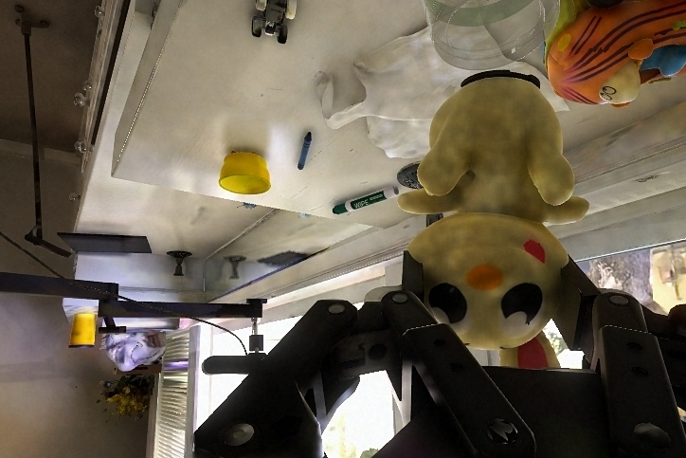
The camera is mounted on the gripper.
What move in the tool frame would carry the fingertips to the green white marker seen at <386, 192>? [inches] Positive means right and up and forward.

-2.5, -3.4, 17.0

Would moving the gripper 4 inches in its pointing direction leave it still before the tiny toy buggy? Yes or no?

Yes

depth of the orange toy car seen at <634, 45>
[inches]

10.5

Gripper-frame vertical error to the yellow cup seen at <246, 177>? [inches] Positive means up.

-1.8

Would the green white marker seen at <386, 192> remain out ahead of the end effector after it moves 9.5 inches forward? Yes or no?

Yes

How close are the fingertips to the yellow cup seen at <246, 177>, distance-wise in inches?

16.6

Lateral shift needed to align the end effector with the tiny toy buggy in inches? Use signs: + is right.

-4.4

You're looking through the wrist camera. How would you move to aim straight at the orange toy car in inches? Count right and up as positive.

4.4, 3.5

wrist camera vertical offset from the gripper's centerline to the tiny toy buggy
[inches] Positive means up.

4.4

